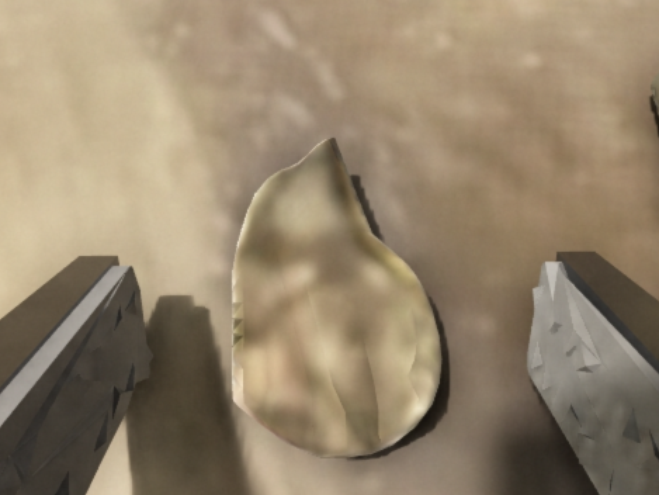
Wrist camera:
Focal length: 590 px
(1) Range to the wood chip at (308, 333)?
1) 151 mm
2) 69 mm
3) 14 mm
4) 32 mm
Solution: 2) 69 mm
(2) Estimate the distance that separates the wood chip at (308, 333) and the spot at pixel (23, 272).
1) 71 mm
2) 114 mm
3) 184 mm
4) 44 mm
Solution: 4) 44 mm
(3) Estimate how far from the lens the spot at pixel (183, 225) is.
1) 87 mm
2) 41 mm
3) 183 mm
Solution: 1) 87 mm
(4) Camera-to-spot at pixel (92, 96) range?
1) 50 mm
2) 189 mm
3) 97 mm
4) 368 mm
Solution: 3) 97 mm
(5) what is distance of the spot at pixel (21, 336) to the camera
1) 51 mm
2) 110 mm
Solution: 1) 51 mm
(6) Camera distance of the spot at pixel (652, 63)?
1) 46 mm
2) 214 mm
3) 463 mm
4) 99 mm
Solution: 4) 99 mm
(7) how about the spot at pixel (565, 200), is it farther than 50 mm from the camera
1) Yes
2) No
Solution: 1) Yes
